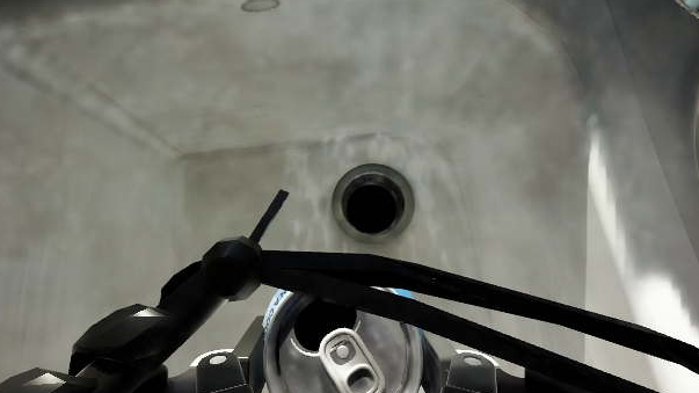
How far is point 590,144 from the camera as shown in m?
0.19

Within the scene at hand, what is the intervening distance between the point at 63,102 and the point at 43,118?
0.03 meters

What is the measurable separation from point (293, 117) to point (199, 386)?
1.087ft

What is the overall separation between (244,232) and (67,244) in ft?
0.62

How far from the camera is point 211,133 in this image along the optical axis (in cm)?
38.3

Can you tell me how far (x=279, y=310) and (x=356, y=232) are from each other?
1.047ft

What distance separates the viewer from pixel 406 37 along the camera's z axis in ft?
0.87

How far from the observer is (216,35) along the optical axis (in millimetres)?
237

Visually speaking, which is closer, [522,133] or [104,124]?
[522,133]

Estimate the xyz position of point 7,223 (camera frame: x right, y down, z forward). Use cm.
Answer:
(-24.3, 1.9, 20.6)

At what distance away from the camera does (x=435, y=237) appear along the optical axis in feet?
1.36

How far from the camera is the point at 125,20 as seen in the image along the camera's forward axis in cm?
21.4

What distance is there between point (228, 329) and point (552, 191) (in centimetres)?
37.7

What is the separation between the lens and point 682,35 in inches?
7.62

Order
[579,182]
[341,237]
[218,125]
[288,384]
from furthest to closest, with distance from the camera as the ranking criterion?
[341,237], [218,125], [579,182], [288,384]

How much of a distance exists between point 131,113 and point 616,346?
45.1 centimetres

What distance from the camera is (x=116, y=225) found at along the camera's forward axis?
1.008 ft

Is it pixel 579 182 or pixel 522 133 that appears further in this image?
pixel 522 133

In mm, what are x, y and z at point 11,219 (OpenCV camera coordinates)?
(-243, 17, 209)

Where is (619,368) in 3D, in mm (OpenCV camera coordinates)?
(160, 102, 192)

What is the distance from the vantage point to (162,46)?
0.24 metres

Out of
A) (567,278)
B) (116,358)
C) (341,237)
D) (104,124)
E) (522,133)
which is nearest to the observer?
(116,358)

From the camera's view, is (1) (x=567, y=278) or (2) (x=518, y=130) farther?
(2) (x=518, y=130)
